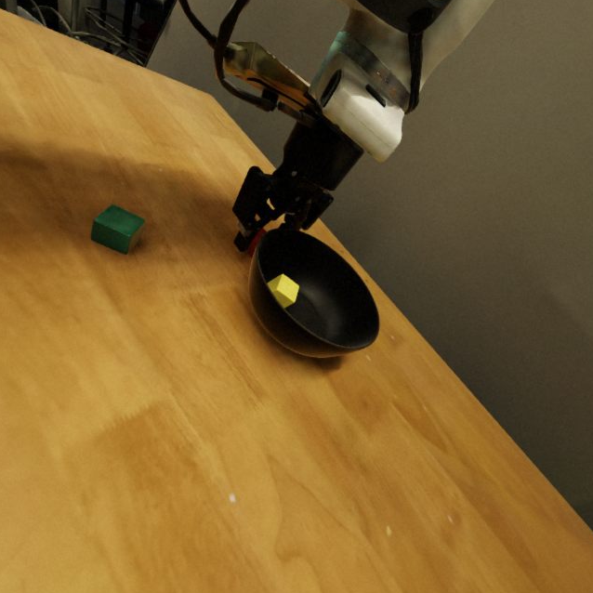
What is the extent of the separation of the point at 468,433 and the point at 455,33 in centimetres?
47.2

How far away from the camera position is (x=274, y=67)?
248 mm

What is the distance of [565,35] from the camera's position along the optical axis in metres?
0.420

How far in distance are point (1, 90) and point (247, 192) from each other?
31.5 centimetres

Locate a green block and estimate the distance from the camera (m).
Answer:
[117,233], 0.231 m

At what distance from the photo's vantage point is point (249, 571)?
6.22 inches

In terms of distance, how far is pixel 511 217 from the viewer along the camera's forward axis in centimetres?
46.9

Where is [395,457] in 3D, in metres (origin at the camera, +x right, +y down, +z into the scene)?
(0.107, 0.182, 0.292)

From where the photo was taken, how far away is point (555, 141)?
43.5 centimetres

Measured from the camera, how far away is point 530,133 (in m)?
0.446

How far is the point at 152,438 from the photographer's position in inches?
6.68

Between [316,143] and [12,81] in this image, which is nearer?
[316,143]

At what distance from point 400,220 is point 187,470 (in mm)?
540

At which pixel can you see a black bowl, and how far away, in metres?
[332, 311], 0.371 metres

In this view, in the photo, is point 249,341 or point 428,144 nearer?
point 249,341

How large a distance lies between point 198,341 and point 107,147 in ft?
0.978

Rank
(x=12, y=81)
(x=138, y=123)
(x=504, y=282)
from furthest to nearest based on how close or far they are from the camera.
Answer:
(x=504, y=282), (x=138, y=123), (x=12, y=81)

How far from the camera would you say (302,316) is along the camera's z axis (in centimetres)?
34.2

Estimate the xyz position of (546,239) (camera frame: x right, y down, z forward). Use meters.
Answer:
(0.392, -0.088, 0.453)
